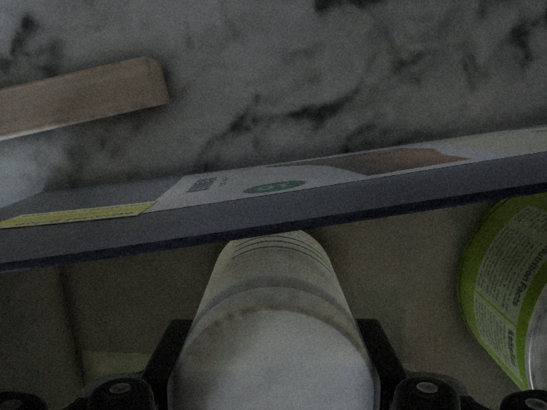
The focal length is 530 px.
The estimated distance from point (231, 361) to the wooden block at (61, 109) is 10.8 centimetres.
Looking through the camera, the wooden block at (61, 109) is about 17.5 centimetres away.
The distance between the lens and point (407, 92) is 20.1 centimetres.
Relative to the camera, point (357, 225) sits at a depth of 20.8 centimetres.
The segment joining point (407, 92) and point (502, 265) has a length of 7.2 centimetres.
